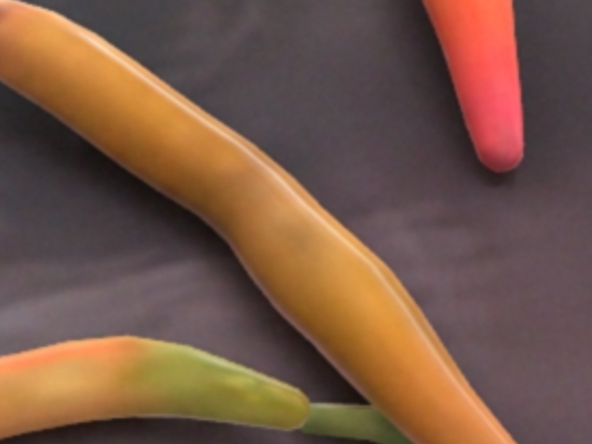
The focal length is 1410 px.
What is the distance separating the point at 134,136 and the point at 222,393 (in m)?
0.035

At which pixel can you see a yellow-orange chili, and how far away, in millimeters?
(113, 100), 148 millimeters

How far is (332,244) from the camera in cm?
13.3

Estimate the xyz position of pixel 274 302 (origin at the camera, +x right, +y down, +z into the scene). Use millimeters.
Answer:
(-2, 8, 137)

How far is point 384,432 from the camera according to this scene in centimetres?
12.6

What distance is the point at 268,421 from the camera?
12.3 cm

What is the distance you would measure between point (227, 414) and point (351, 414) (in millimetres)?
11

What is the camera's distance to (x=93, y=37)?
6.06 inches

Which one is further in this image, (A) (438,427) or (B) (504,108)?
(B) (504,108)

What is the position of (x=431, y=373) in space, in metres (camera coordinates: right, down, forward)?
(0.012, 0.013, 0.122)

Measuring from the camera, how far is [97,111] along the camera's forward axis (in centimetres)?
14.9

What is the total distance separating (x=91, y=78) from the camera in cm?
14.9

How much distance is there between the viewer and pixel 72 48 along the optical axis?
0.151 metres

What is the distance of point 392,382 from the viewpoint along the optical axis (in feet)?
0.403

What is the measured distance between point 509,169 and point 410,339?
3.6cm
